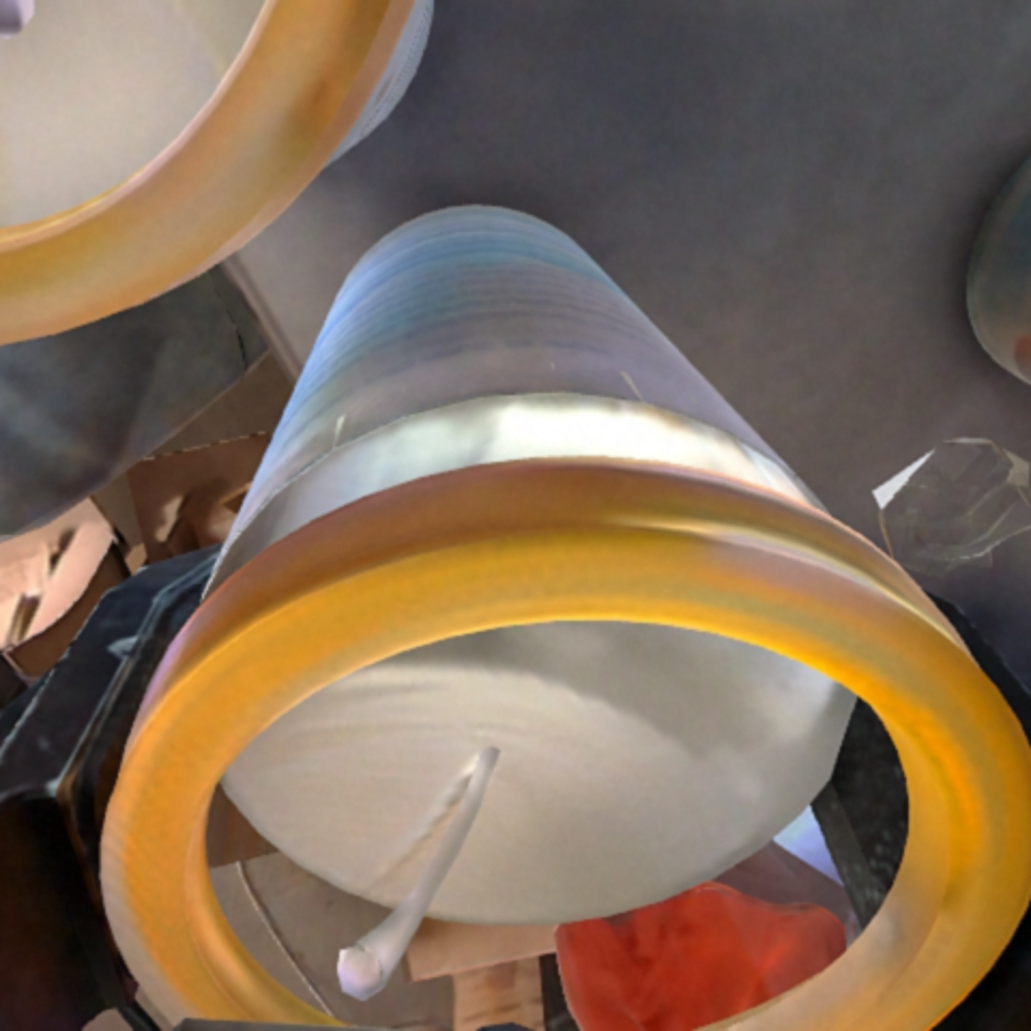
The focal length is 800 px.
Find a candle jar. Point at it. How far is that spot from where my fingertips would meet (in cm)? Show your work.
Where the fingertips would meet: at (498, 551), depth: about 10.8 cm
Candle jar: at (611, 778), depth: about 8.8 cm
Ahead = object depth - fingertip depth = 8.8 - 10.8 = -2.0 cm
Right of the fingertips: about 1.0 cm
Down from the fingertips: about 2.4 cm
Distance = sqrt(ahead^2 + right^2 + down^2) = sqrt((-2.0)^2 + 1.0^2 + 2.4^2) = 3.3 cm
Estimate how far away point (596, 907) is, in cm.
9.5
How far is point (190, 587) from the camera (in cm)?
8.6
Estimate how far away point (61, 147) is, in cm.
7.0
